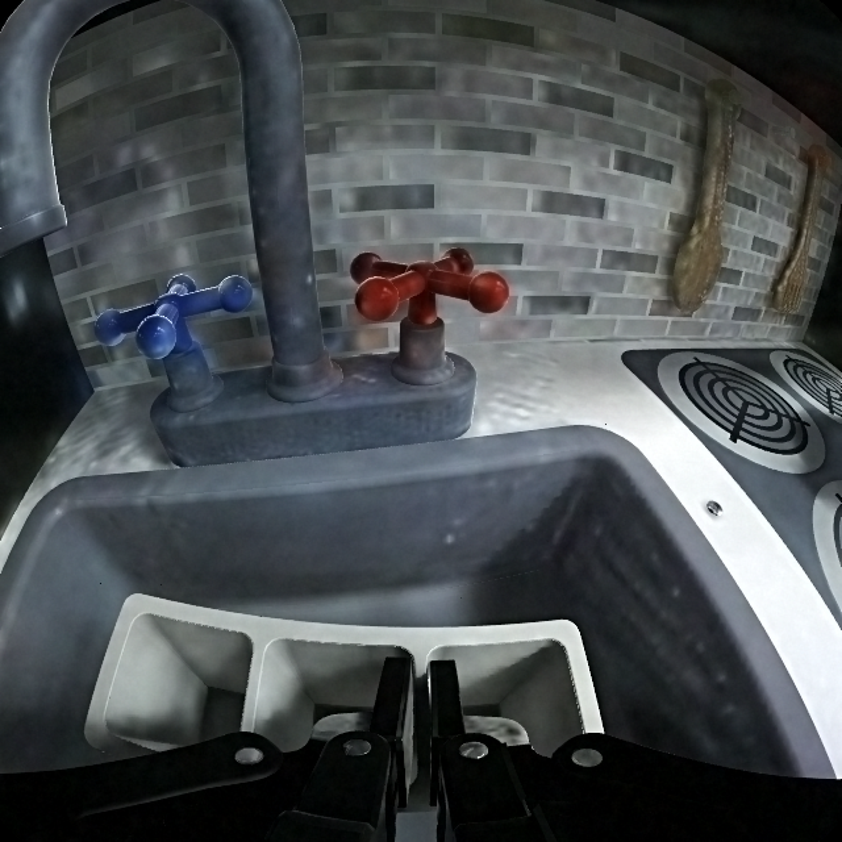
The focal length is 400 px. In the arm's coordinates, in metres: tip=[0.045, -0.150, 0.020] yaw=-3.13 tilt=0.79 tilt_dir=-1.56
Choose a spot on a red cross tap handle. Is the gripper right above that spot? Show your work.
Red cross tap handle: pixel (424, 284)
Going straight down, the gripper lands at: (418, 718)
Offset right in the image ≈ 0.001 m
Offset up in the image ≈ 0.094 m
Image right, in the arm's axes = (cos(yaw), sin(yaw)) = (cos(-3.13), sin(-3.13)) = (-1.000, -0.012)
Image up, in the arm's axes = (-sin(yaw), cos(yaw)) = (0.012, -1.000)
Move = offset right · image right + offset up · image up = 0.001 · (-1.000, -0.012) + 0.094 · (0.012, -1.000) = (0.000, -0.094) m
Target = tip + move = (0.045, -0.150) + (0.000, -0.094) = (0.045, -0.244) m
Length of the move = √(0.000² + (-0.094)²) = 0.094 m
Lined up (within 0.02 m)? 0.094 ≥ 0.02, so no
